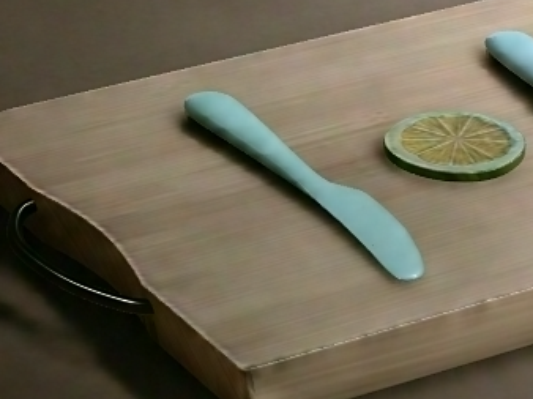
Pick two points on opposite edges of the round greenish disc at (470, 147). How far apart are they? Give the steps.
Real size ~ 5.5 cm
Endpoints: (383, 147), (525, 147)
Apparent size = 525 - 383 = 142 px
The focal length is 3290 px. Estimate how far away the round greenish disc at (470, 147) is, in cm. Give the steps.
Depth = focal length * real size / apparent size = 3290 * 5.5 / 142 = 127.4 cm
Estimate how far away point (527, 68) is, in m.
1.336
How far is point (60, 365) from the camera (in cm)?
117.1
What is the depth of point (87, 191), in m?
1.242
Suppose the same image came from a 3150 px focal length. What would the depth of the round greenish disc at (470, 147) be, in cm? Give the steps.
Depth = focal length * real size / apparent size = 3150 * 5.5 / 142 = 122.0 cm
